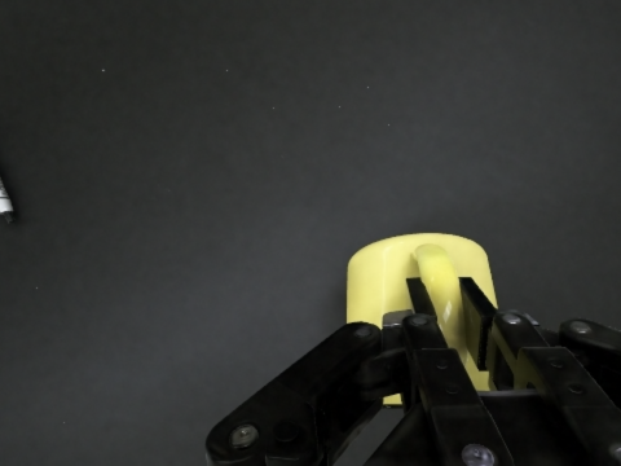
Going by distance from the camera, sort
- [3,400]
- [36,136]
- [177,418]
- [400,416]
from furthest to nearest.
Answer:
[36,136]
[3,400]
[177,418]
[400,416]

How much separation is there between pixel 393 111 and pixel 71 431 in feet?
1.128

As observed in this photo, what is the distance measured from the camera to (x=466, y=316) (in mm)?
142

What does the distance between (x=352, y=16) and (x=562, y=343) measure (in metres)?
0.304

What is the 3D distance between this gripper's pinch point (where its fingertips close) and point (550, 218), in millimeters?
173

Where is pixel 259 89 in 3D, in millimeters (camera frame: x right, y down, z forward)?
(-40, -118, 321)

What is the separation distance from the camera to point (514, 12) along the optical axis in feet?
0.982

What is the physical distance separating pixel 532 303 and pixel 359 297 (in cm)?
15.1

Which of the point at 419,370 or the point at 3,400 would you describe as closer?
the point at 419,370

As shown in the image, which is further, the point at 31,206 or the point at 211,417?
the point at 31,206

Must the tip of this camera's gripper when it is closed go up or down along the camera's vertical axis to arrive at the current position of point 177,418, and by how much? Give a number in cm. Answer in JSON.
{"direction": "down", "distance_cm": 10.7}

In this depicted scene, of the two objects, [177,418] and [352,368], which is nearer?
[352,368]

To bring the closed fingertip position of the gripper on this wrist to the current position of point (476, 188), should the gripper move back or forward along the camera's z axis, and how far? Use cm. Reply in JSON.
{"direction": "forward", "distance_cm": 12.1}

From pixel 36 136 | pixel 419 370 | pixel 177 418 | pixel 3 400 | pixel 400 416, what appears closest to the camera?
pixel 419 370

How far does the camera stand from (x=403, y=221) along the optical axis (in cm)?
28.9

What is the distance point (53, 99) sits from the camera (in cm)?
34.5

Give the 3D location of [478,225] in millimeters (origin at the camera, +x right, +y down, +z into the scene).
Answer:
(129, -5, 280)

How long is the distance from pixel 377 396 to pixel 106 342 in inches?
10.28

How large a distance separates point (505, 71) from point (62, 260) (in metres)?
0.383

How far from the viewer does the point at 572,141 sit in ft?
0.913

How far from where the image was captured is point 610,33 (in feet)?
0.937

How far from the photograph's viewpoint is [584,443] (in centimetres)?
6.4

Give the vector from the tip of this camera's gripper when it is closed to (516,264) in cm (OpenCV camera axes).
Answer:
(9.9, -0.5, 10.9)

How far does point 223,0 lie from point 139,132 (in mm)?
134

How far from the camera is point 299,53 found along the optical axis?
0.320m

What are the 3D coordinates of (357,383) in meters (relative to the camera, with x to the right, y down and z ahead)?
(0.015, 0.046, 0.115)

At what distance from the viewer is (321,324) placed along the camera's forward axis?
11.29 inches
